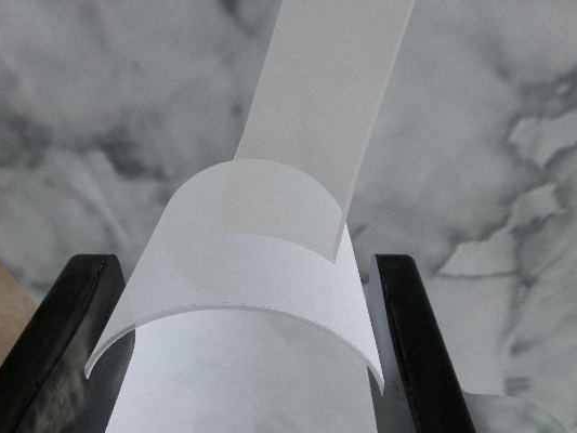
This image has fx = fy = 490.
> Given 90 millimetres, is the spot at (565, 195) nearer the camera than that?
no
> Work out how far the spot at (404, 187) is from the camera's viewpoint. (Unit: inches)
4.4 inches
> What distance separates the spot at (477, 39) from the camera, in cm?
9.4 centimetres
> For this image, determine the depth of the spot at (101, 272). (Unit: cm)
7.6 centimetres
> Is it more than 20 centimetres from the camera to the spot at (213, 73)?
no
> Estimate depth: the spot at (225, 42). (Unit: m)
0.094 metres
